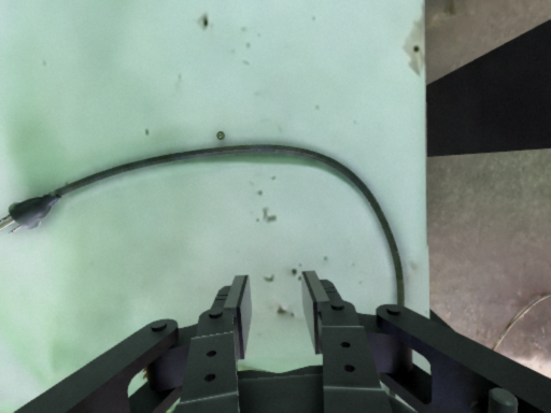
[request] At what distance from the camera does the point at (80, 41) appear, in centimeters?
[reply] 26.0
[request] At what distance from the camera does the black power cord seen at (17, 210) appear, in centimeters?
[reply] 25.7
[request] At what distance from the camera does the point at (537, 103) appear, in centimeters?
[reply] 35.0
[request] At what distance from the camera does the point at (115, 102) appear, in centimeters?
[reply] 26.6
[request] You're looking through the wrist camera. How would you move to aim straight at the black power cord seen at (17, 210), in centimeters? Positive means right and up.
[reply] [-22.0, 2.5]
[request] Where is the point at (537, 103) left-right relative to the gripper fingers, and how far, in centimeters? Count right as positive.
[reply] 31.1
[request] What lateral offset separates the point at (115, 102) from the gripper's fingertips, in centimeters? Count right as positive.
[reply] -14.0
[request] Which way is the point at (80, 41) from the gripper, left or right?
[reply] left
